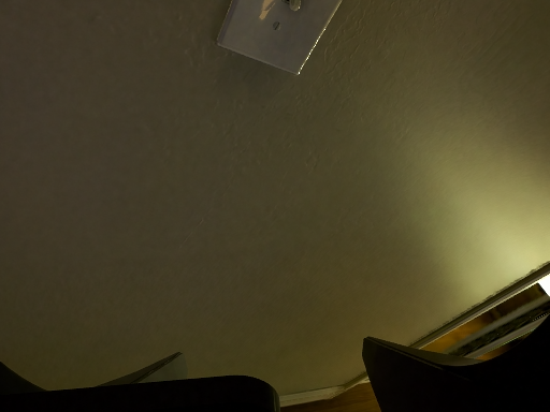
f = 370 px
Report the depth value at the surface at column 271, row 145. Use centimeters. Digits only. 40
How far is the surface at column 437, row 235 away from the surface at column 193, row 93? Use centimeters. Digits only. 52
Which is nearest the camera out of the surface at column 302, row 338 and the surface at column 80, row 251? surface at column 80, row 251
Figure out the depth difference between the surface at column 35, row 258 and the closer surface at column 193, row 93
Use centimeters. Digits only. 12
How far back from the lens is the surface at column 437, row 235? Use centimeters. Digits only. 67
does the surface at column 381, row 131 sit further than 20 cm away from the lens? Yes.
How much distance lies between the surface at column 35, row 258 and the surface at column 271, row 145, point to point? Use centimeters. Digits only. 31
